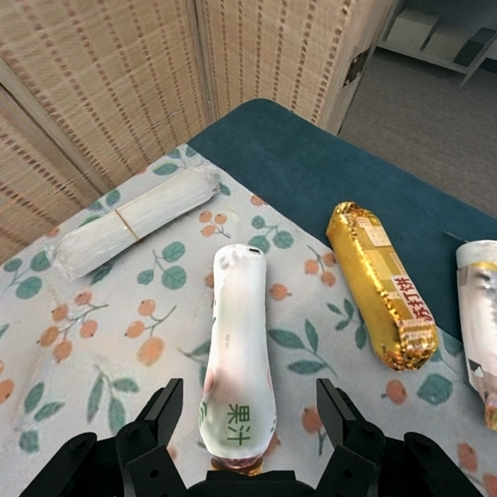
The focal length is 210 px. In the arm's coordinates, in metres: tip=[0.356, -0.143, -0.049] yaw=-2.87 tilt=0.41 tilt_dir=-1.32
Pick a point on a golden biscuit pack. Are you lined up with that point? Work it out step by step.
Golden biscuit pack: at (358, 250)
Where the gripper would land: (248, 378)
Gap right in the picture ≈ 0.132 m
Gap up in the picture ≈ 0.129 m
Picture right, in the arm's axes = (cos(yaw), sin(yaw)) = (cos(-2.87), sin(-2.87)) = (-0.963, -0.268)
Picture up, in the arm's axes = (-sin(yaw), cos(yaw)) = (0.268, -0.963)
Move = gap right × picture right + gap up × picture up = 0.132 × (-0.963, -0.268) + 0.129 × (0.268, -0.963) = (-0.093, -0.160) m
New position = tip + move = (0.356, -0.143) + (-0.093, -0.160) = (0.263, -0.303) m
Length of the move = √((-0.093)² + (-0.160)²) = 0.185 m
Lined up (within 0.02 m)? 0.185 ≥ 0.02, so no
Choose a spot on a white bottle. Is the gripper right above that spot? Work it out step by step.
White bottle: at (231, 446)
Where the gripper would land: (248, 378)
Gap right in the picture ≈ -0.013 m
Gap up in the picture ≈ -0.044 m
Picture right, in the arm's axes = (cos(yaw), sin(yaw)) = (cos(-2.87), sin(-2.87)) = (-0.963, -0.268)
Picture up, in the arm's axes = (-sin(yaw), cos(yaw)) = (0.268, -0.963)
Move = gap right × picture right + gap up × picture up = -0.013 × (-0.963, -0.268) + (-0.044) × (0.268, -0.963) = (0.001, 0.046) m
New position = tip + move = (0.356, -0.143) + (0.001, 0.046) = (0.357, -0.097) m
Length of the move = √(0.001² + 0.046²) = 0.046 m
Lined up (within 0.02 m)? 0.046 ≥ 0.02, so no
